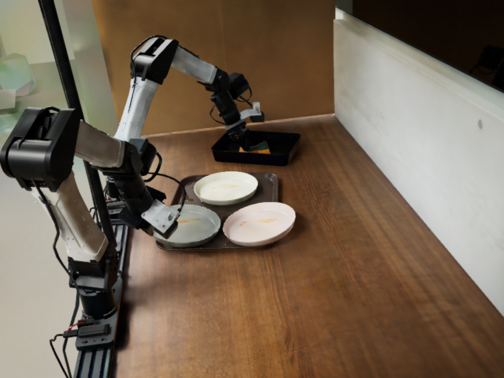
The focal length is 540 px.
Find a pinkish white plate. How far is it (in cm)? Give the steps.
Position in the image: (280, 220)
Endpoints: (223, 233), (295, 215)
Apparent size = sqrt((295 - 223)**2 + (233 - 215)**2) = 74 px
Real size ~ 18.4 cm
Depth = focal length * real size / apparent size = 540 * 18.4 / 74 = 134.3 cm
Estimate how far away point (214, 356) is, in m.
0.986
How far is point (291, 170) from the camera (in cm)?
166.8
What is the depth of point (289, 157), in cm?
168.6
